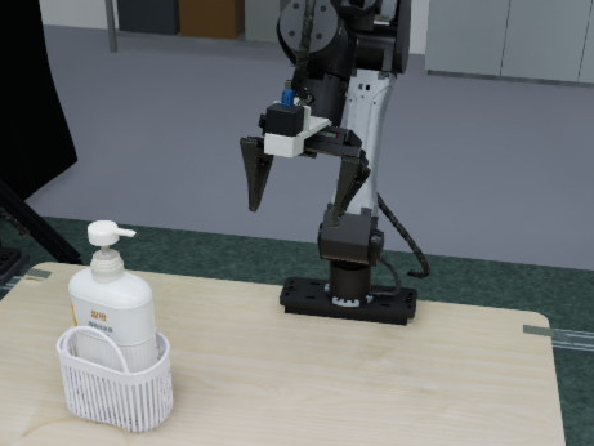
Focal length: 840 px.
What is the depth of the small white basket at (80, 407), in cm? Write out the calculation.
Real size: about 12.6 cm
Edge pixels: (63, 378), (171, 378)
Size in pixels = 171 - 63 = 108 px
Distance = focal length * real size / size in pixels = 840 * 12.6 / 108 = 98.0 cm
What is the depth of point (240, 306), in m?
1.242
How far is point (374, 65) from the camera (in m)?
1.132
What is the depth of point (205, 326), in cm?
119.1
